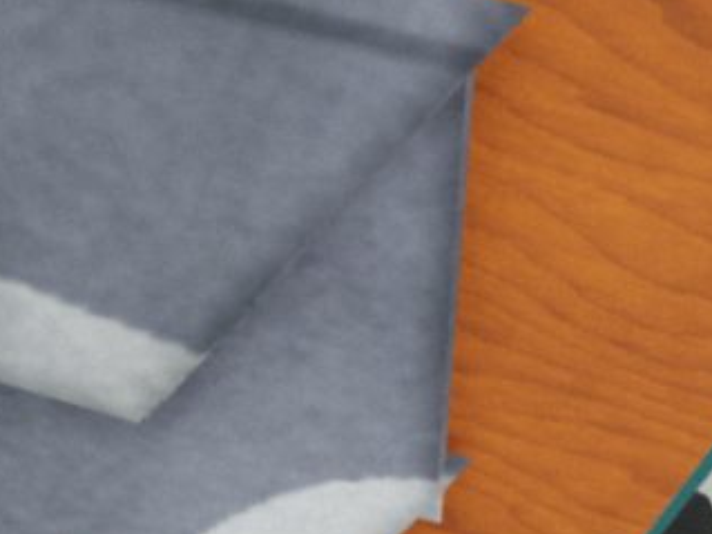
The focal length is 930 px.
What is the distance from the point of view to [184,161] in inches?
3.81

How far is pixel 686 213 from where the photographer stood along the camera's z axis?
0.11 m

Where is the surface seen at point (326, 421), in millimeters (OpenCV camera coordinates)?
(-4, 20, 122)

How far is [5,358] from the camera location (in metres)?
0.11

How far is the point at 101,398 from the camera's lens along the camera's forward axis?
0.368ft

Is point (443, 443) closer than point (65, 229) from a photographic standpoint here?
No

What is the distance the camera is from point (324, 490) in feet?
0.42

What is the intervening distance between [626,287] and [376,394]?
0.03m

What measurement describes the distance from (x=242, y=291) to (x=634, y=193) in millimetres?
47

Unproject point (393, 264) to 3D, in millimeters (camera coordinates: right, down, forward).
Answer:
(4, 0, 110)

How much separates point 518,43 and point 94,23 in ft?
0.15

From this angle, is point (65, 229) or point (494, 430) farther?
point (494, 430)

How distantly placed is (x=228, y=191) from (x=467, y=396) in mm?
47

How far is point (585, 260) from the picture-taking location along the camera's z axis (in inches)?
4.58

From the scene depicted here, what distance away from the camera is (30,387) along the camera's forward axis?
0.11 meters

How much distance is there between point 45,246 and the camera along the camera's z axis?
0.331 feet

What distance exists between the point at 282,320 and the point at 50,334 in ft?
0.09

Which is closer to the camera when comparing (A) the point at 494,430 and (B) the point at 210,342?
(B) the point at 210,342

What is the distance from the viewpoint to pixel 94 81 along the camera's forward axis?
0.09 m

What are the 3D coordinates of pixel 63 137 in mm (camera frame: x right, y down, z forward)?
(-30, -13, 95)
